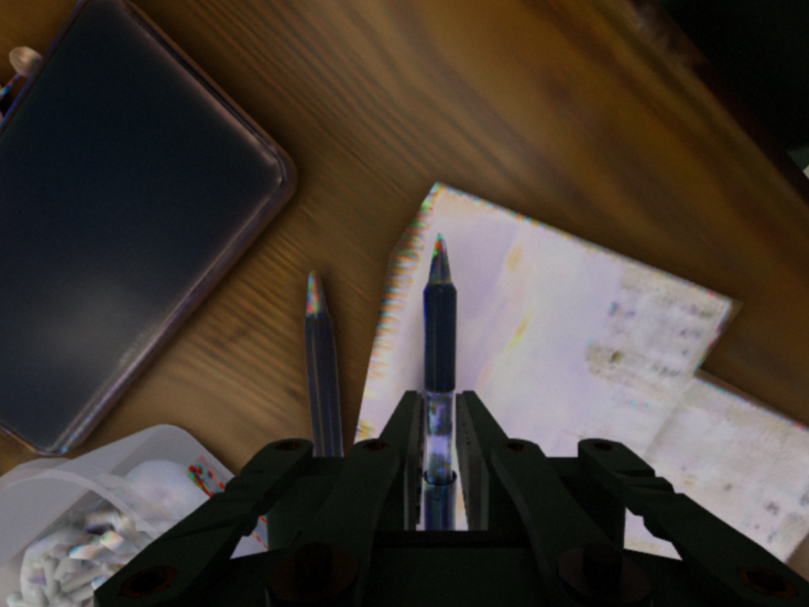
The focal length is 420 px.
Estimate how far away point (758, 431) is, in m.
0.186
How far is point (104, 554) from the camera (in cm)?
17.0
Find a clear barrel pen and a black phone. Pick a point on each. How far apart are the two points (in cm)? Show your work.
Clear barrel pen: pixel (436, 361), depth ≈ 15.9 cm
Black phone: pixel (62, 321), depth ≈ 16.4 cm
Difference across the image ≈ 14.5 cm
Depth difference = 16.4 - 15.9 = 0.5 cm
Total distance = sqrt(difference across the image^2 + depth difference^2) = sqrt(14.5^2 + 0.5^2) = 14.5 cm
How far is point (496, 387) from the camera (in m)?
0.180
